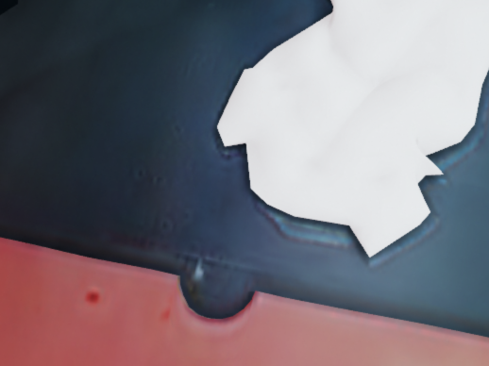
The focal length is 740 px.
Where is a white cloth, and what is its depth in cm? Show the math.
Location: (381, 108)
Endpoints: (295, 35), (473, 124)
Apparent span = sqrt((473 - 295)^2 + (124 - 35)^2) = 199 px
Actual span ≈ 9.4 cm
Distance from the camera = focal length * actual span / apparent span = 740 * 9.4 / 199 = 35.0 cm
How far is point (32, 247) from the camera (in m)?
0.357
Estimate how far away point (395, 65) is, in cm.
34.6
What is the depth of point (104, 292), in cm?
35.1
